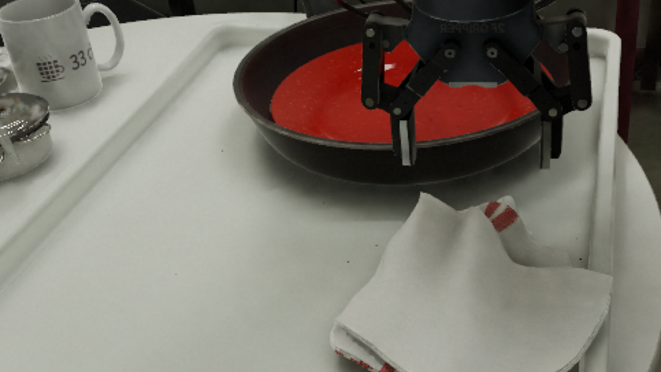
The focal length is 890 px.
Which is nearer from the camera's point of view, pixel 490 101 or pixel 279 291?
pixel 279 291

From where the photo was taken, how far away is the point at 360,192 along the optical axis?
72.5cm

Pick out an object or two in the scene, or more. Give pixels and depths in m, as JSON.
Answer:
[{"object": "white mug", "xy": [60, 59], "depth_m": 0.899}, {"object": "white cloth", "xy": [494, 333], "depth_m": 0.537}]

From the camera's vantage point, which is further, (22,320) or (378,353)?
(22,320)

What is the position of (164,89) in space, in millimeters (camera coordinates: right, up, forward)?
(-163, 95, 884)

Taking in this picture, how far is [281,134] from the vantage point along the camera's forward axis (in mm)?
716

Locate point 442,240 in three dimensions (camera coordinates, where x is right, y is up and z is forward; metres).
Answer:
(0.077, -0.037, 0.604)

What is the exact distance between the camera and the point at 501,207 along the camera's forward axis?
0.601 metres

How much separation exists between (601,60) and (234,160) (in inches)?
15.10

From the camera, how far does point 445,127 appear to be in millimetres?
784

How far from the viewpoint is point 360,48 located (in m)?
0.908

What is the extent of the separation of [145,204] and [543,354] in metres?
0.379

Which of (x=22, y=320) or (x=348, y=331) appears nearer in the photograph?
(x=348, y=331)

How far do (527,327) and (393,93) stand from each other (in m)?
0.173

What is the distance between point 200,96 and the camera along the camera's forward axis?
2.998ft

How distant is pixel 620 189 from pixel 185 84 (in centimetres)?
45.7

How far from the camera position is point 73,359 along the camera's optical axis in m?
0.590

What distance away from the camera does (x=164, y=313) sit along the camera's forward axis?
62.0cm
